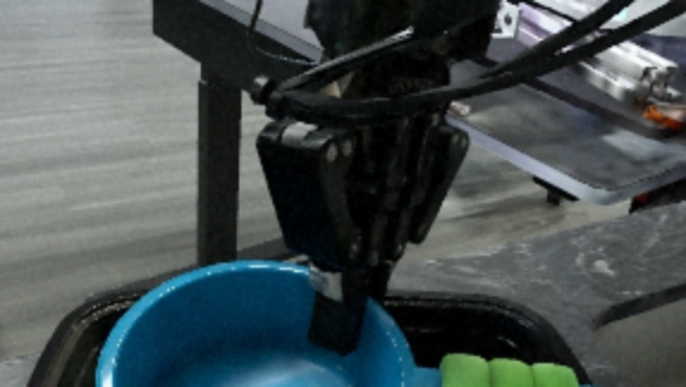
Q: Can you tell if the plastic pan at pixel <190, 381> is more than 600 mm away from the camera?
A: No
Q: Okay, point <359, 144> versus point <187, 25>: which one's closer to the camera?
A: Point <359, 144>
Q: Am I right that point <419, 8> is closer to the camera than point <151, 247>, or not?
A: Yes
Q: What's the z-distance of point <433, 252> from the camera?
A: 2243 mm
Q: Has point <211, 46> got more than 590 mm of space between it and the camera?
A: Yes
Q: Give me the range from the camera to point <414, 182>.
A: 339 mm
